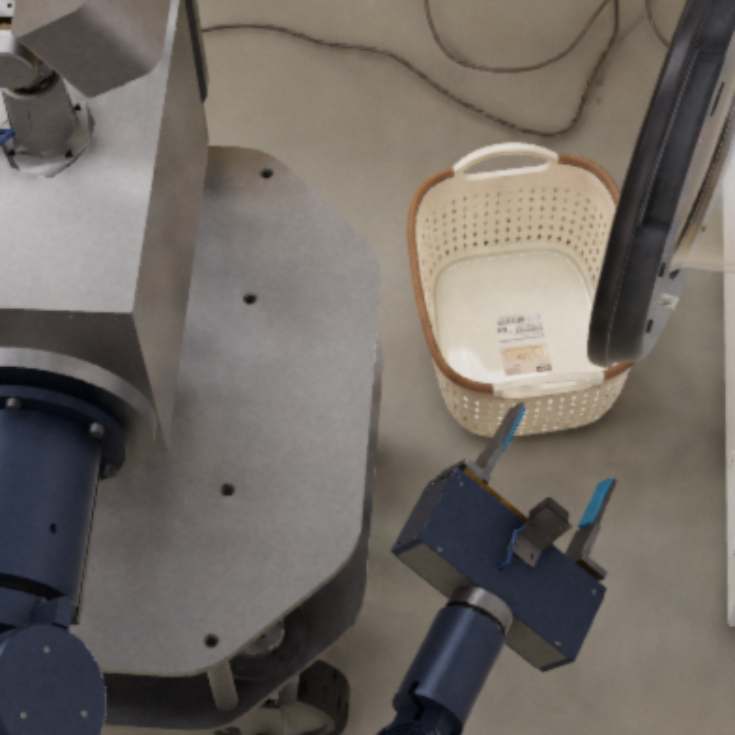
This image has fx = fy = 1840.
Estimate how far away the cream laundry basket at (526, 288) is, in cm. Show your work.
Physical span ≈ 31.6 cm
Opposite edges: (507, 144), (532, 433)
Span in the image = sqrt((532 - 507)^2 + (433 - 144)^2) = 290 px
Distance from the camera = focal length * physical span / span in the image = 1840 * 31.6 / 290 = 200.5 cm
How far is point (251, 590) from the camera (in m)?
1.54
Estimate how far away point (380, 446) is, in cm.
203.7
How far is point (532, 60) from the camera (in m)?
2.26
